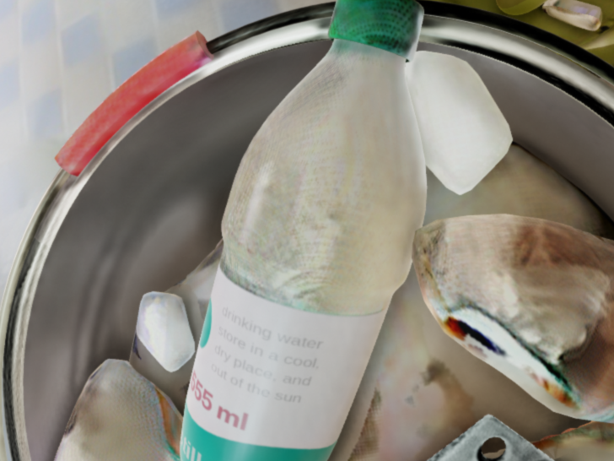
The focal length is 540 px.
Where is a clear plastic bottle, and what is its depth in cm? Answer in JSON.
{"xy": [347, 174], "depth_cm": 15.1}
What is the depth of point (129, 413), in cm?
22.9
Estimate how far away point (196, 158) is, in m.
0.270
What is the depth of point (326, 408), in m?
0.176
